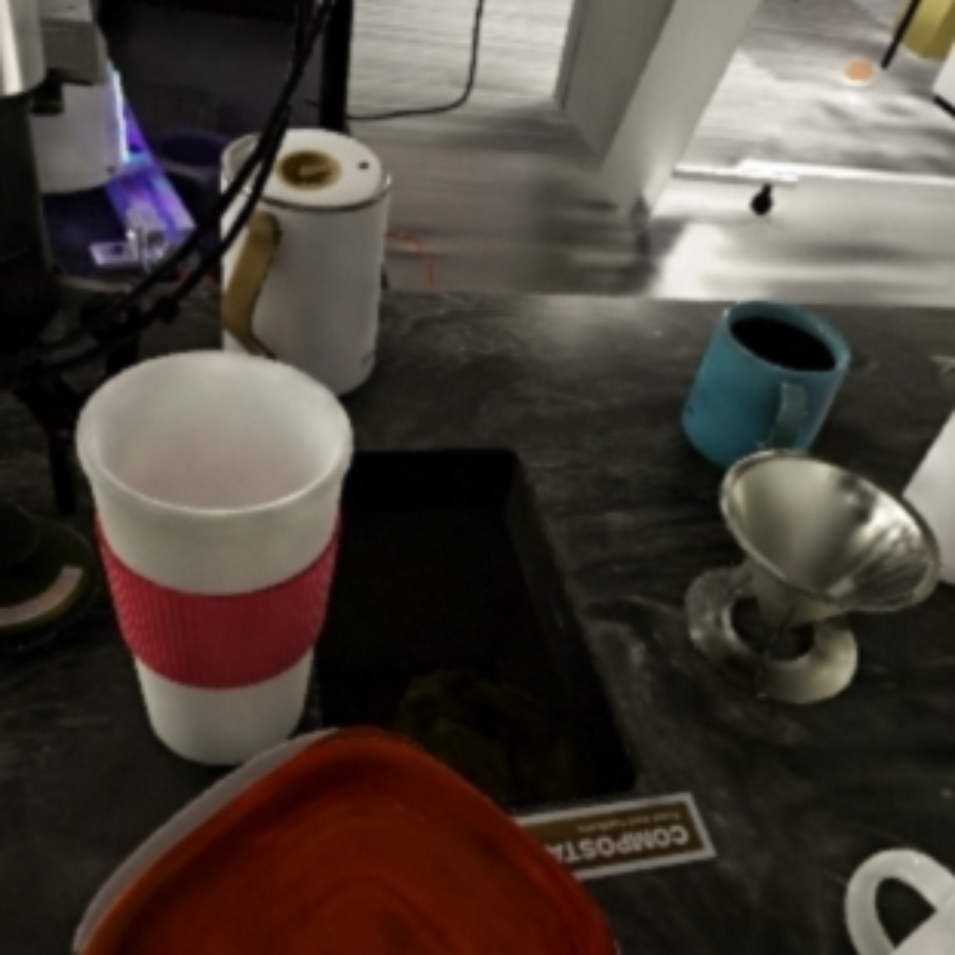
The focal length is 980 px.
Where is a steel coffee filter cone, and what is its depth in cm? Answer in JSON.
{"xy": [809, 545], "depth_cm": 52.6}
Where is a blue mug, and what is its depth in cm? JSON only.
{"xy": [802, 357], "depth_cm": 63.4}
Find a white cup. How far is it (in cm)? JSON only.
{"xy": [152, 443], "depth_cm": 36.5}
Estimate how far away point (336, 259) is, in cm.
53.9
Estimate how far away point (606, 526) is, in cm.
57.4
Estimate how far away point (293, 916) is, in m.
0.329
